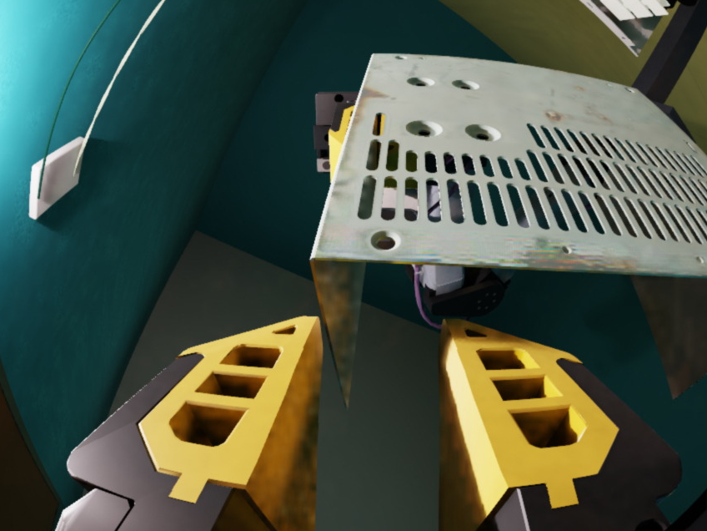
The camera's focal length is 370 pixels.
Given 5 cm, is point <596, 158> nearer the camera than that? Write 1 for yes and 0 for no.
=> 0
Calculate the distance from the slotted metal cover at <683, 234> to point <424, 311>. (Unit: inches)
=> Best guess: 16.1 in.
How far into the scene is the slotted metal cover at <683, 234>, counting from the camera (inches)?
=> The depth is 4.7 in.
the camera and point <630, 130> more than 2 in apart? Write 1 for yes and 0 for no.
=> 1
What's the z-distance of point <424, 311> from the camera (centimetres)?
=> Around 51.6 cm.
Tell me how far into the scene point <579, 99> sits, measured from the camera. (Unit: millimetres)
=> Close to 125 mm.
